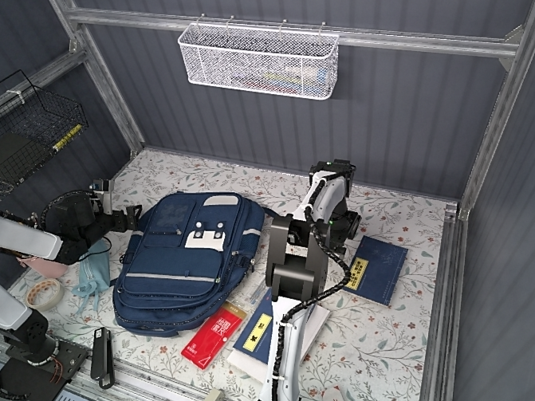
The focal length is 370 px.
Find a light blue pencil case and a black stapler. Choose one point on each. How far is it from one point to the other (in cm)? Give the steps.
Light blue pencil case: at (91, 280), depth ~ 96.3 cm
Black stapler: at (103, 367), depth ~ 80.6 cm
Gap in the image plane ~ 20.6 cm
Depth gap = 96.3 - 80.6 = 15.7 cm
Straight-line distance = sqrt(gap in the image plane**2 + depth gap**2) = sqrt(20.6**2 + 15.7**2) = 25.9 cm
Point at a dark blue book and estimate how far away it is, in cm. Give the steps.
Location: (376, 259)
Edge pixels: (351, 262), (398, 278)
Span in the image = sqrt((398 - 351)**2 + (278 - 262)**2) = 50 px
Real span ~ 12.5 cm
Distance = focal length * real span / span in the image = 370 * 12.5 / 50 = 92.5 cm
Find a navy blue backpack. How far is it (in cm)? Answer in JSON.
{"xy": [169, 245], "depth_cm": 101.6}
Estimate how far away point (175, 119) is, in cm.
127.9
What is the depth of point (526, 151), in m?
0.62
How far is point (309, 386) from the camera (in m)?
0.79
